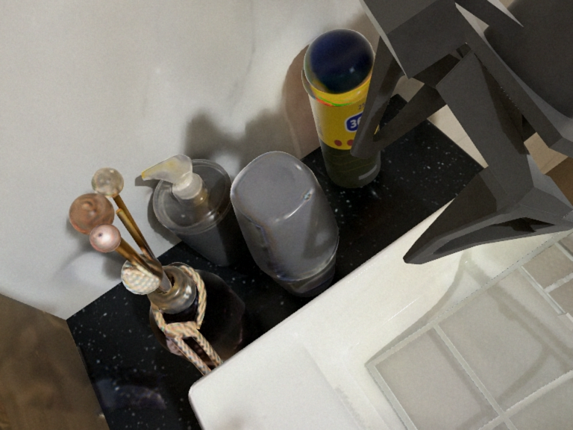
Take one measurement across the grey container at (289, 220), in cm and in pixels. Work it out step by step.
Real span ≈ 7.4 cm
Opposite edges: (244, 236), (325, 196)
Apparent span = √((325 - 244)² + (236 - 196)²) = 90 px
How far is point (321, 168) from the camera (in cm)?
57.8
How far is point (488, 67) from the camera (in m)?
0.196
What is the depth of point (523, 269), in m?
0.379
